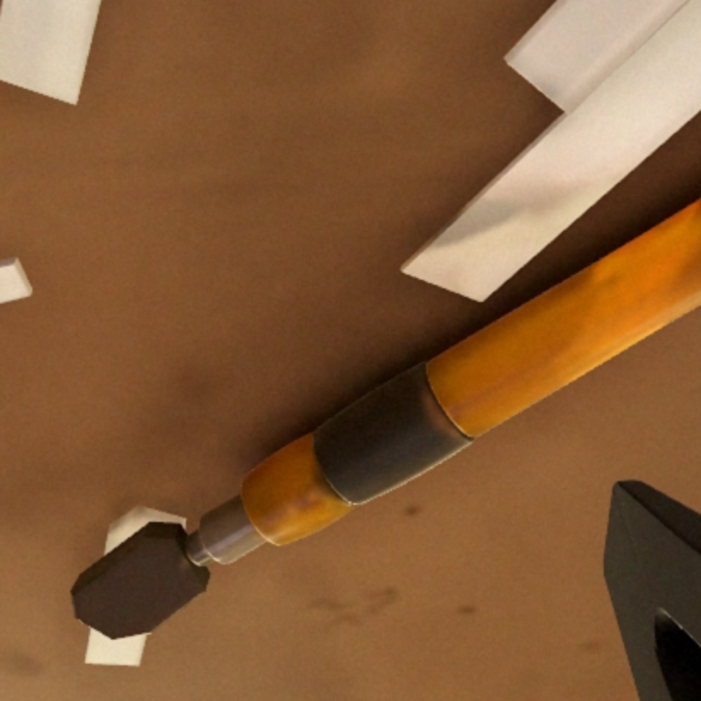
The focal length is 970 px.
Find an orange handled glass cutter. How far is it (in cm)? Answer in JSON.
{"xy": [116, 594], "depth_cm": 18.2}
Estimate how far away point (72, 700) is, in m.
0.223
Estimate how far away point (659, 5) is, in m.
0.124
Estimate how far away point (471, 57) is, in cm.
13.7
